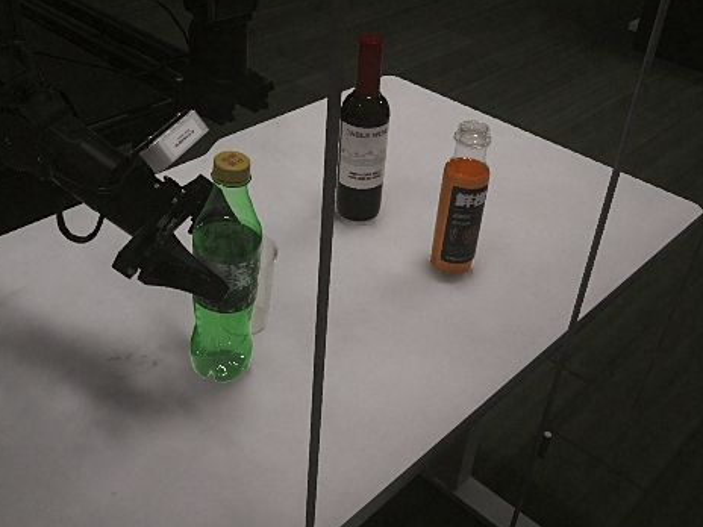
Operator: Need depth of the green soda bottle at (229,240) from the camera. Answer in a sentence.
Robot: The green soda bottle at (229,240) is at a depth of 26.5 inches.
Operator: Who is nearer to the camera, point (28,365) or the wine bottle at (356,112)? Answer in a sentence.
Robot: Looking at point (28,365) and the wine bottle at (356,112), what sits nearer the lens is point (28,365).
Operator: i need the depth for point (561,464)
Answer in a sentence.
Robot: From the lens, point (561,464) is about 66.8 inches away.
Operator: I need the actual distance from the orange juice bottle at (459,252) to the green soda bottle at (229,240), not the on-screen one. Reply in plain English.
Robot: Straight-line distance, the orange juice bottle at (459,252) to the green soda bottle at (229,240): 13.8 inches.
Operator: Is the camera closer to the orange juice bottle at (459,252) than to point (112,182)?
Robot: No
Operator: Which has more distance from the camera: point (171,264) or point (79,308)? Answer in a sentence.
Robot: Of point (79,308) and point (171,264), the one sitting further away is point (79,308).
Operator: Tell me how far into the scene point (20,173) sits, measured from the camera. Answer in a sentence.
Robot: The estimated depth of point (20,173) from the camera is 45.2 inches.
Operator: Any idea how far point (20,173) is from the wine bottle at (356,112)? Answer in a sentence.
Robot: Between point (20,173) and the wine bottle at (356,112), the distance is 20.7 inches.
